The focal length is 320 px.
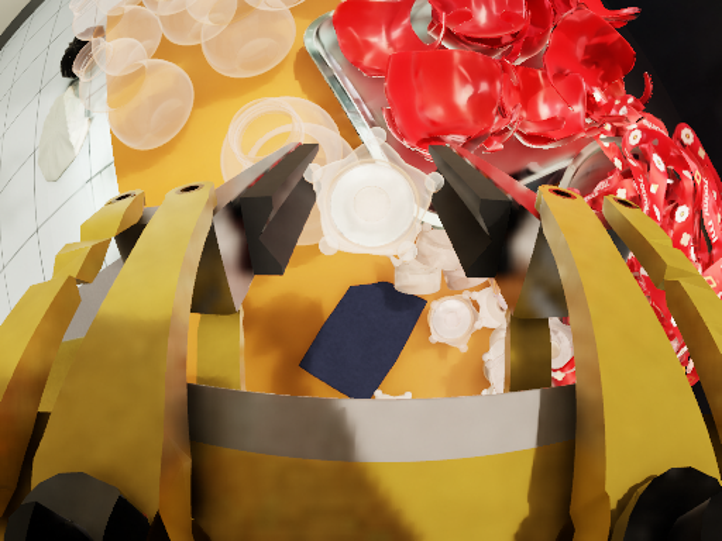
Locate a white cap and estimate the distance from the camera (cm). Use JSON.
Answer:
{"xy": [381, 207], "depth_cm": 12.7}

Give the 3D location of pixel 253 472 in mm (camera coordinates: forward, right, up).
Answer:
(16, -7, -13)

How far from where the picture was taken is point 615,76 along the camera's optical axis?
0.201 metres

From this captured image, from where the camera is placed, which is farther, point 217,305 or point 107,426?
point 217,305

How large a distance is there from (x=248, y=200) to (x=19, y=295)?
1.210 meters

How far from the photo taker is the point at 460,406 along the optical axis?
0.021 meters

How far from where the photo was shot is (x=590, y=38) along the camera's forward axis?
0.635 ft

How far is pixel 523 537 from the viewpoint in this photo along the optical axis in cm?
1.2

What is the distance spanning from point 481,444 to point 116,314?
31 millimetres

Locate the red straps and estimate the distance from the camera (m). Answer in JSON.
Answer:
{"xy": [683, 219], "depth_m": 0.155}

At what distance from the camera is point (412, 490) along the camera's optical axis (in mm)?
16

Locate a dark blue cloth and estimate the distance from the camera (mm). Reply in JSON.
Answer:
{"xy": [374, 350], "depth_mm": 276}

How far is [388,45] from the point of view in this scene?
0.272 metres

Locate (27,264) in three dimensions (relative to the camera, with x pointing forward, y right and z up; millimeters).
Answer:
(587, -1038, 20)

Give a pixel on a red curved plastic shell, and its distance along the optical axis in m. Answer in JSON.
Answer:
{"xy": [581, 47], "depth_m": 0.205}

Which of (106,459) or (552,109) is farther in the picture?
(552,109)

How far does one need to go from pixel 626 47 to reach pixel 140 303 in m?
0.378

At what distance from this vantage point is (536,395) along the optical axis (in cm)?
2.1

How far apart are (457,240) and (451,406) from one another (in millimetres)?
67

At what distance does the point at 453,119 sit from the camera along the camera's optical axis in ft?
0.820

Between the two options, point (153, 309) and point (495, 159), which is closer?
point (153, 309)
